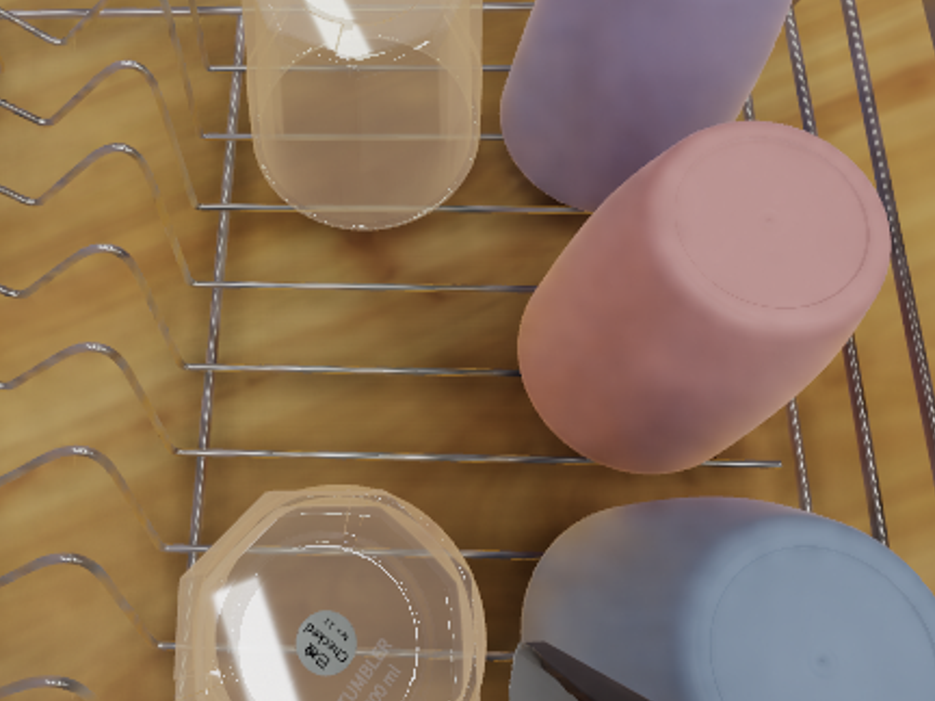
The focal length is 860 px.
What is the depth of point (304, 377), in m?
0.322
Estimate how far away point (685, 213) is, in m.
0.190
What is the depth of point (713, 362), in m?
0.194
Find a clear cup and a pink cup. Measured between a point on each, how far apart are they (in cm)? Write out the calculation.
Clear cup: pixel (353, 1), depth: about 23.5 cm
Pink cup: pixel (661, 360), depth: about 20.3 cm
Offset across the image: about 12.0 cm
Depth offset = 23.5 - 20.3 = 3.2 cm
Distance = sqrt(offset across the image^2 + depth offset^2) = sqrt(12.0^2 + 3.2^2) = 12.4 cm
